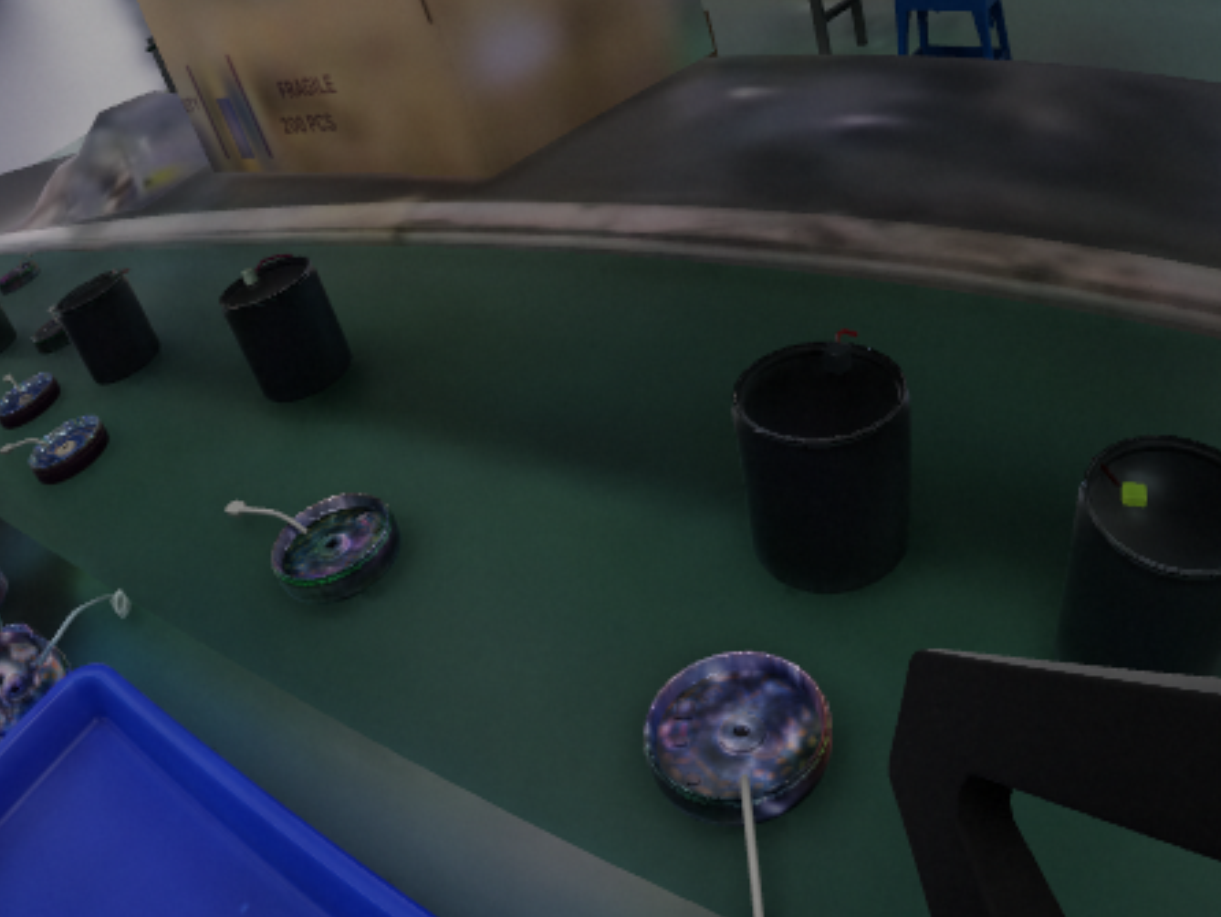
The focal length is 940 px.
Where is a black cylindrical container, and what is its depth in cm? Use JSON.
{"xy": [841, 496], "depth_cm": 31.2}
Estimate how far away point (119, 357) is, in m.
0.717
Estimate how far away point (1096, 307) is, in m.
0.422
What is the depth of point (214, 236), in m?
0.949
